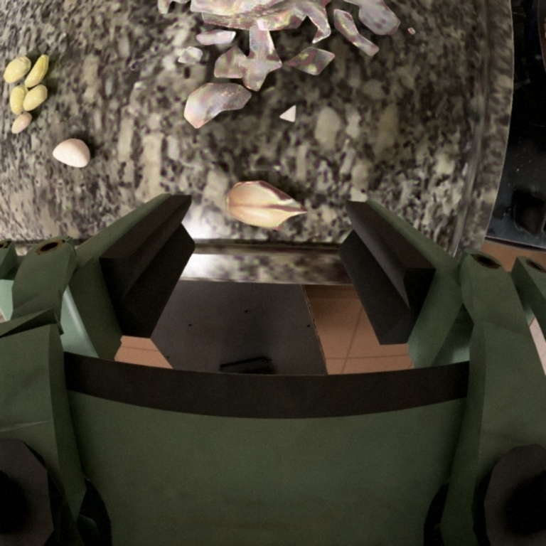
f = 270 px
**From the fingertips, how far forward (along the gripper axis) is the garlic skin near 370,9?
(A) 6.4 centimeters
(B) 3.3 centimeters
(C) 12.6 centimeters**
B

**does the unpeeled garlic clove near 267,208 fall within 4.5 centimeters of gripper tips
(A) Yes
(B) No**
A

**In the tool frame, what is the left/right and up/down move toward the garlic husk near 341,25?
(A) right by 3.4 centimeters, then up by 8.8 centimeters
(B) right by 3.4 centimeters, then down by 8.8 centimeters
(C) left by 3.4 centimeters, then down by 8.8 centimeters
(D) left by 3.4 centimeters, then up by 8.8 centimeters**
A

**The gripper needs to line up with the garlic skin near 370,9; what side-to-side move does that take?
(A) left by 4.8 centimeters
(B) right by 4.8 centimeters**
B

